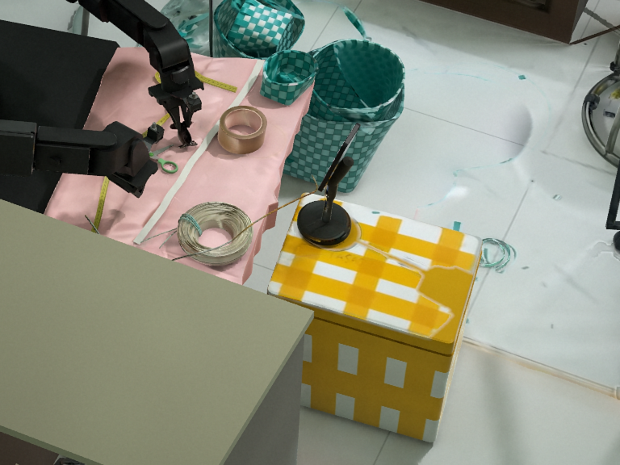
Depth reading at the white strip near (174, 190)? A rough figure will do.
3.5 m.
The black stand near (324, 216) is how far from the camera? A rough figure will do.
3.3 m.
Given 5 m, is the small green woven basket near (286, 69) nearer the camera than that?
Yes.
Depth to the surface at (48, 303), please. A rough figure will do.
2.7 m.
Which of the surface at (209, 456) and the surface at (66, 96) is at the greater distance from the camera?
The surface at (66, 96).
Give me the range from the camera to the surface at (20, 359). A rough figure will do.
2.6 m.
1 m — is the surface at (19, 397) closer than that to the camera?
No.
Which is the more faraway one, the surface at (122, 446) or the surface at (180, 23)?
The surface at (180, 23).
